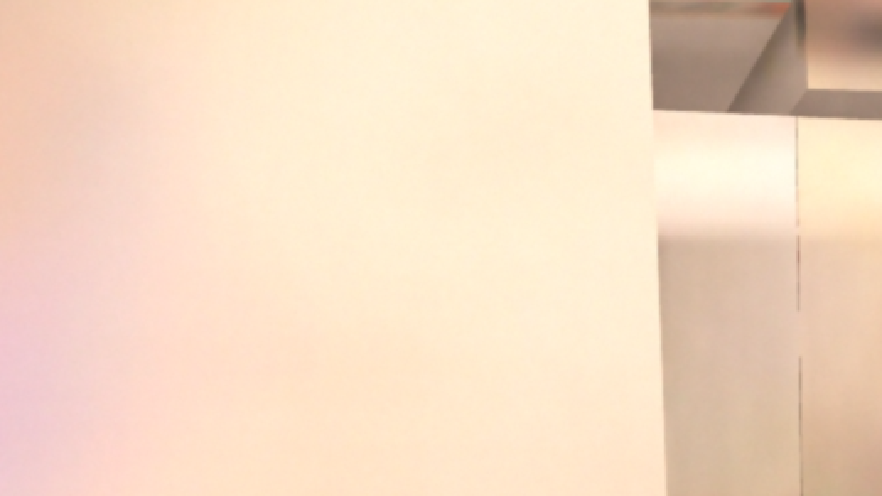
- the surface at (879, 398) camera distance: 0.224 m
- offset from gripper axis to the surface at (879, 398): 0.083 m right, then 0.056 m down
